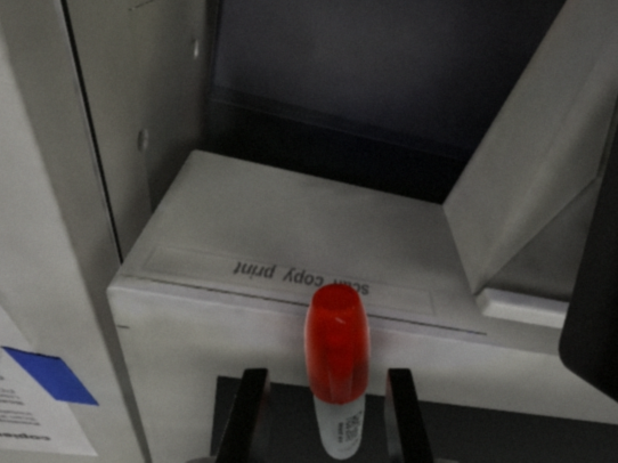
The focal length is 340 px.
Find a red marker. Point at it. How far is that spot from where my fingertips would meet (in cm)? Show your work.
Where the fingertips would meet: at (327, 386), depth ≈ 11.2 cm
Red marker: at (346, 427), depth ≈ 14.1 cm
Ahead = object depth − fingertip depth = 14.1 − 11.2 = 2.9 cm
Right of the fingertips ≈ 0.7 cm
Down from the fingertips ≈ 3.1 cm
Straight-line distance = √(ahead² + right² + down²) = √(2.9² + 0.7² + 3.1²) = 4.3 cm
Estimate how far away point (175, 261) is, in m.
0.12
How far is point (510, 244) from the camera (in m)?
0.14
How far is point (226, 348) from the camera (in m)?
0.14
